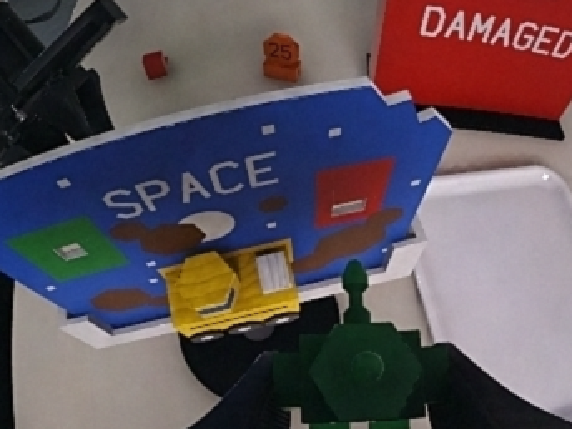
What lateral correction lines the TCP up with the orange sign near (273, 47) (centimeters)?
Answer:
7.1 cm left
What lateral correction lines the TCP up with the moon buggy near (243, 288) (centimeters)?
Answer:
5.0 cm left
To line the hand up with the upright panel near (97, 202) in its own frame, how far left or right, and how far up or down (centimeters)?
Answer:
9.0 cm left / 4.7 cm up
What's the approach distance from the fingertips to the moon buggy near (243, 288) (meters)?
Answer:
0.080 m
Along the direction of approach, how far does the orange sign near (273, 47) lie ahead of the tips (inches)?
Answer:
15.0 in
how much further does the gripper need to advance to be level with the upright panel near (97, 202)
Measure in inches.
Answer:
1.2 in
